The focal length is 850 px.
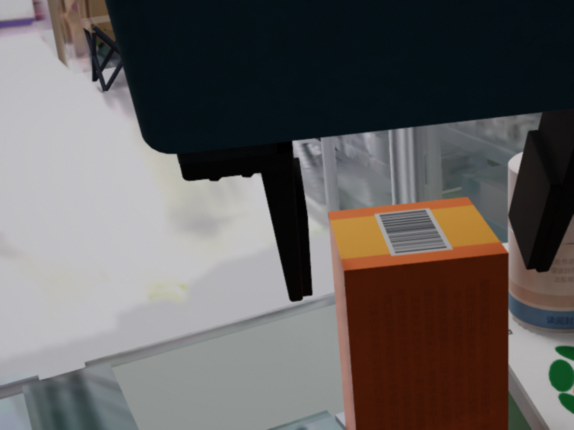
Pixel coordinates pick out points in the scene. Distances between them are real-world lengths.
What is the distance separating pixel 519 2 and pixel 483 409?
0.139 metres

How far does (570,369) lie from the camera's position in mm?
318

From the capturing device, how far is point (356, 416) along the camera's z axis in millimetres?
260

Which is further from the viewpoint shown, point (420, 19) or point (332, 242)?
point (332, 242)

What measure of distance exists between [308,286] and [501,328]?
5.9 centimetres

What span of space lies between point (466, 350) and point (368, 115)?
9.7 centimetres

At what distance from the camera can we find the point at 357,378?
0.255 m

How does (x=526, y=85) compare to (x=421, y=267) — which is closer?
(x=526, y=85)

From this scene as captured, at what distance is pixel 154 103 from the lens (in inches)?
7.04

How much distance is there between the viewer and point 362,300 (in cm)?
24.6

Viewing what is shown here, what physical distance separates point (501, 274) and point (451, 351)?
0.028m

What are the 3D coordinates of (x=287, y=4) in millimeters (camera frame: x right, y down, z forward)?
(0, -40, 162)

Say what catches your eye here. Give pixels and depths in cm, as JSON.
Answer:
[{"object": "orange medicine box", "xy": [399, 356], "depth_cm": 25.3}]

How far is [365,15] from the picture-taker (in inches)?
6.54

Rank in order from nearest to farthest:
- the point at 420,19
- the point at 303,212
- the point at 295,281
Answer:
the point at 420,19 < the point at 303,212 < the point at 295,281

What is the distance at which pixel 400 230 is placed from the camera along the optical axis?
265mm

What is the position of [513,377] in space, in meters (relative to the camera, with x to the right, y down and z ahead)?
(0.085, 0.061, 0.319)

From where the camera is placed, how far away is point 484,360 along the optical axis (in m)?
0.255
